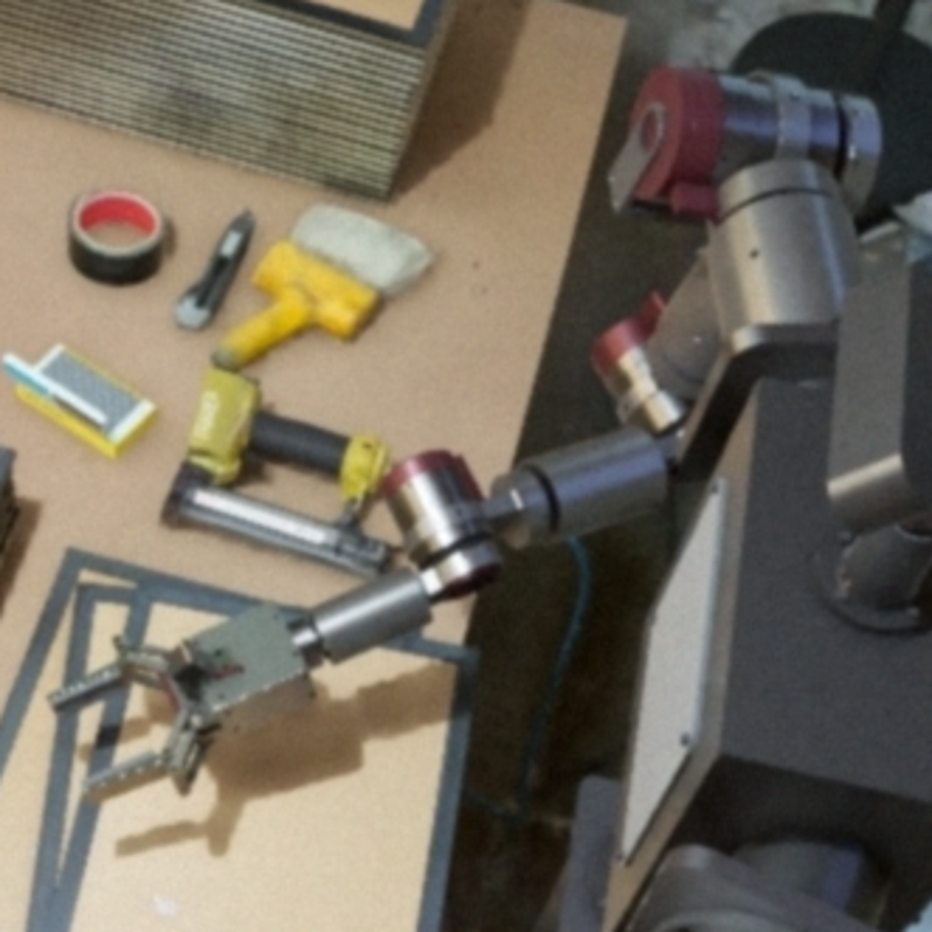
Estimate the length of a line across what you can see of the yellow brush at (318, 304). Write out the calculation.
True span ≈ 12.3 cm
Edges: (265, 256), (351, 334)
Apparent span = √((351 - 265)² + (334 - 256)²) = 116 px
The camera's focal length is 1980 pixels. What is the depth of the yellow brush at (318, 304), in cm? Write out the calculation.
Distance from the camera = focal length × true span / apparent span = 1980 × 12.3 / 116 = 209.9 cm
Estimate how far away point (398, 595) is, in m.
1.548
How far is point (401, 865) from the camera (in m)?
1.631
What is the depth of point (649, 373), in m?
1.667
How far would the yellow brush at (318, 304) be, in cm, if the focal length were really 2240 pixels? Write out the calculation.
Distance from the camera = focal length × true span / apparent span = 2240 × 12.3 / 116 = 237.5 cm
